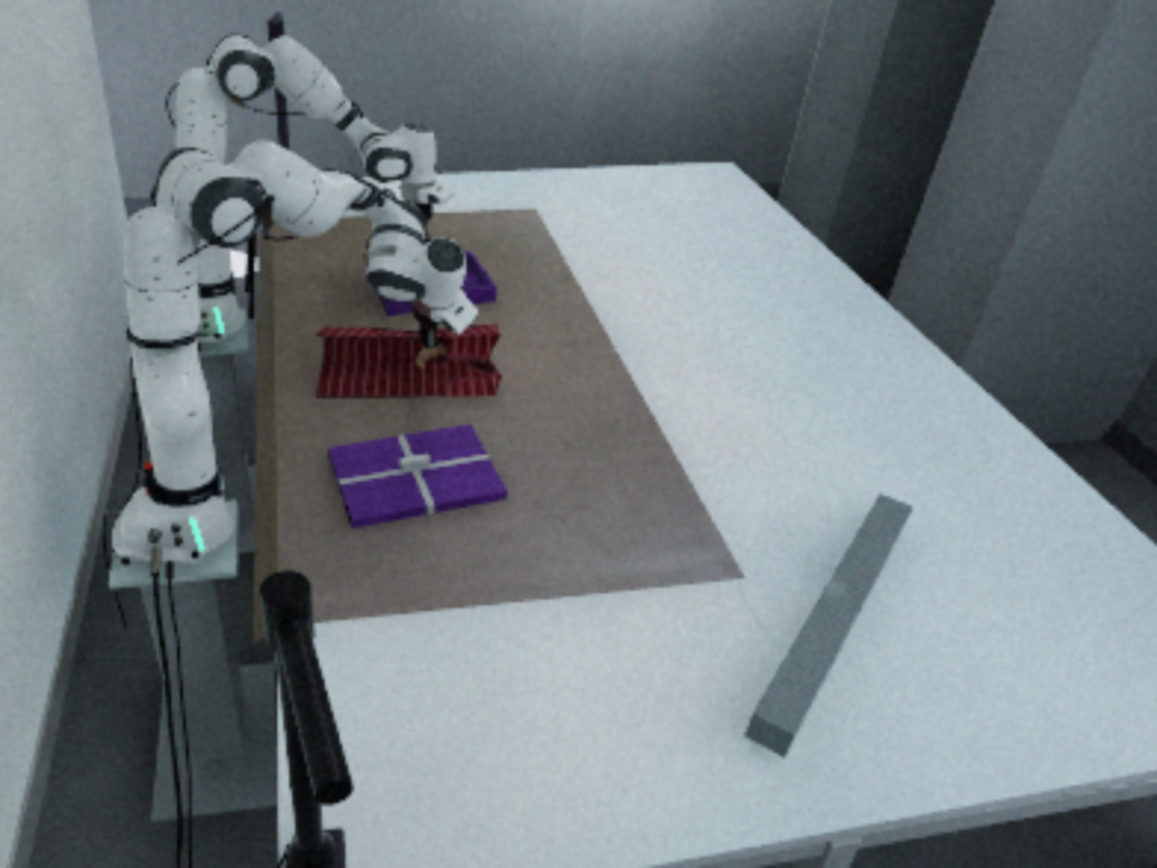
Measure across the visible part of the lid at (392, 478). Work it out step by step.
Real span ≈ 29.6 cm
Edge pixels: (339, 488), (489, 460)
Span in the image = √((489 − 339)² + (488 − 460)²) = 153 px
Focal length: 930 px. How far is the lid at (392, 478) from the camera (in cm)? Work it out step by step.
Depth = focal length × real span / span in the image = 930 × 29.6 / 153 = 179.9 cm
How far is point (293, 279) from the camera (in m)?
2.445
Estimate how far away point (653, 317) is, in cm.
230.3
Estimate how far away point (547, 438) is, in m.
1.894
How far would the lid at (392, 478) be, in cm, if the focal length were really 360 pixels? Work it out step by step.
Depth = focal length × real span / span in the image = 360 × 29.6 / 153 = 69.6 cm
